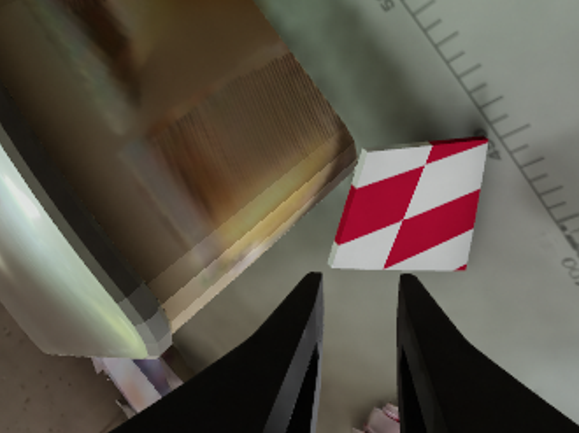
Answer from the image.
Input: Along the camera's optical axis, how much farther is pixel (192, 18) than pixel (100, 274)? No need to be exact.
Output: 3 centimetres
Input: Is pixel (450, 397) further away from the camera than pixel (9, 67)? (yes/no)
Output: no
Input: For this image, determine the depth of pixel (185, 258). No need to be exact.
Output: 13 centimetres
Input: What's the as-the-crow-flies distance from pixel (9, 67) to pixel (450, 397)? No need to be exact.
Output: 11 centimetres
Input: How far back from the lens is pixel (469, 200)? No need to be exact.
Output: 15 centimetres
Input: Can you tell if pixel (134, 235) is more than 7.2 centimetres away from the camera? (yes/no)
Output: yes
Input: What distance separates pixel (192, 18) from pixel (134, 235)? No need to be exact.
Output: 6 centimetres
